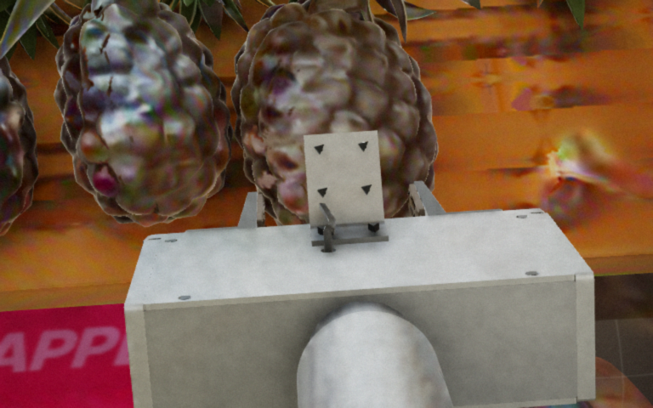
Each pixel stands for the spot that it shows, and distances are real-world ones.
Distance (the spot at pixel <336, 240>, the spot at pixel <116, 403>) ... 34.8 cm
depth of the spot at pixel <116, 403> ... 79.6 cm
3D distance between the spot at pixel <241, 54> and the spot at pixel <439, 254> ... 22.2 cm
viewer distance to the spot at pixel <241, 54> ... 65.8 cm
the spot at pixel <336, 240> depth value ... 48.7 cm
the spot at pixel <388, 203> observed depth ... 63.7 cm
measured distance the spot at pixel <388, 203> to the spot at pixel <403, 3> ... 10.0 cm
